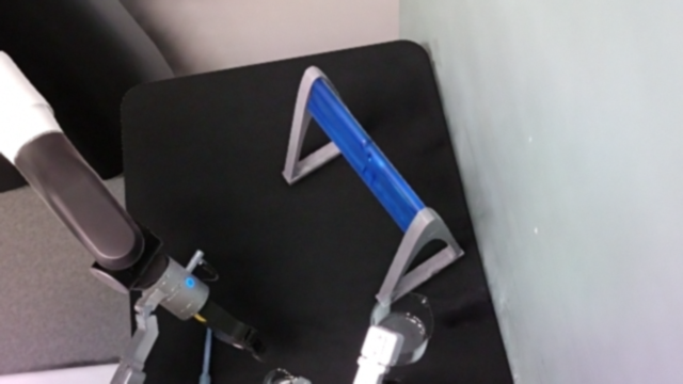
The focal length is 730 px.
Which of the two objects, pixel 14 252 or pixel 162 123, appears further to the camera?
pixel 14 252

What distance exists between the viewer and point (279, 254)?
4.120ft

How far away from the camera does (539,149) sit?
2.611ft

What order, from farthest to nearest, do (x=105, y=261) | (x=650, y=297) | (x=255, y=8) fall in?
(x=255, y=8) → (x=105, y=261) → (x=650, y=297)

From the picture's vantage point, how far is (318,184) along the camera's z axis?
51.45 inches

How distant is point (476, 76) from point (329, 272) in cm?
41.6

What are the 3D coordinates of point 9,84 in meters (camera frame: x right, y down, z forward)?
(-0.445, -0.143, 0.977)

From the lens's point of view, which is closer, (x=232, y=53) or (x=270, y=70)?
(x=270, y=70)

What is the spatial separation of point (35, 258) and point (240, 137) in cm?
103.2

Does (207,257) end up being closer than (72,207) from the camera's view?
No

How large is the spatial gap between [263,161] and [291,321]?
11.94 inches

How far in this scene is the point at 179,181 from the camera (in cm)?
132.3

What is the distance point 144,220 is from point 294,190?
0.270 metres

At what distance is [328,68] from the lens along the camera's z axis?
1406 mm

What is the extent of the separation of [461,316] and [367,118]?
404mm

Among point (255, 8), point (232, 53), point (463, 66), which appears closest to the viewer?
point (463, 66)

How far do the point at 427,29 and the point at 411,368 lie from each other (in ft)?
2.161

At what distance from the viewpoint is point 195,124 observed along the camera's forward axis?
53.96 inches

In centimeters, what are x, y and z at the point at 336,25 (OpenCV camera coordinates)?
(-1.2, -42.6, 186.5)

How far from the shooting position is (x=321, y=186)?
1.305 m

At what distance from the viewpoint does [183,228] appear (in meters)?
1.284

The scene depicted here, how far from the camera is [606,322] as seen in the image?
0.673 m

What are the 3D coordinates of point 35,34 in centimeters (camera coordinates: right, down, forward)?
(-65.4, -33.7, 156.2)
